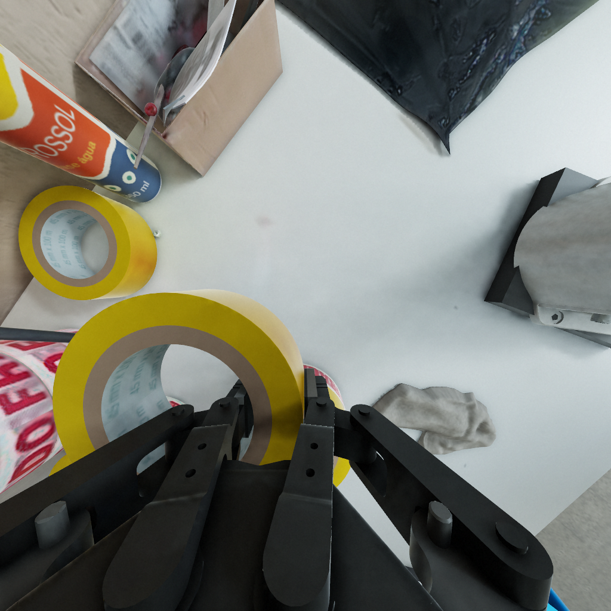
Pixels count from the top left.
Operator: For my depth test, please say which of pixel column 230, row 440 and the grey cleaning cloth located at column 447, row 418 is the farther object. Tell me briefly.
Robot: The grey cleaning cloth located at column 447, row 418 is the farther one.
Operator: For my depth test, please say which of pixel column 348, row 298 and pixel column 373, row 560 is the farther object. Tell me briefly.
Robot: Pixel column 348, row 298 is the farther one.
Operator: How far does pixel column 534, row 288 lie from the point of view of this shot? (Unit: millimetres) Tell me briefly.
Robot: Somewhere near 246 millimeters.
Operator: Using depth, how far is the grey cleaning cloth located at column 447, row 418 from pixel column 373, row 560? (Unit: millimetres) Tell me briefly.
Robot: ~317 millimeters
Operator: From pixel column 565, row 36, how far is pixel column 531, row 312? (Unit: millimetres) Tell me briefly.
Robot: Straight line: 337 millimeters.
